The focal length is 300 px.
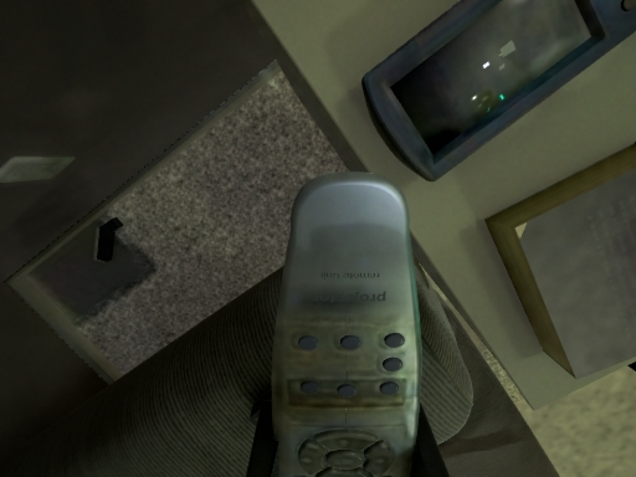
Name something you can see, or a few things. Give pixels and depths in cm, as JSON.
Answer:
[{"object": "silver remote control", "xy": [318, 377], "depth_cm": 8.5}]

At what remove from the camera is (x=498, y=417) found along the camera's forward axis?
26.51 inches

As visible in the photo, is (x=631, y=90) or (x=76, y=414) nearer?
(x=631, y=90)

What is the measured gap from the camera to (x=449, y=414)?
1.043ft

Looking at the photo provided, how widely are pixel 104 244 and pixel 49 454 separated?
0.738 metres

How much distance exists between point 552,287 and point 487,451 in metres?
0.766

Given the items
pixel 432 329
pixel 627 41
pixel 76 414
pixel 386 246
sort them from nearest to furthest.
pixel 386 246 → pixel 627 41 → pixel 432 329 → pixel 76 414

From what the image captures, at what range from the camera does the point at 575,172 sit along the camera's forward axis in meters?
0.171

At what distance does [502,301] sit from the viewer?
194mm

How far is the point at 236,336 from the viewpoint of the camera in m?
0.326

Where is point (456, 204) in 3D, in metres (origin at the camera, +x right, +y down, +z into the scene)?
(0.083, -0.021, 0.178)

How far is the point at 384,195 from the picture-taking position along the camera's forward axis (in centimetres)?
7.1

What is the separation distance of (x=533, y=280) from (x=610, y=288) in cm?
3.9

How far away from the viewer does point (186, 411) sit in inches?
12.54

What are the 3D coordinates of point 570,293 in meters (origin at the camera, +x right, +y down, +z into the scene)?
(0.135, 0.029, 0.158)

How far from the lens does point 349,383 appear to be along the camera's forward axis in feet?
0.279

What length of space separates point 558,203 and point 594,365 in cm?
10.1

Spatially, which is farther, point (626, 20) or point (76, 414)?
point (76, 414)
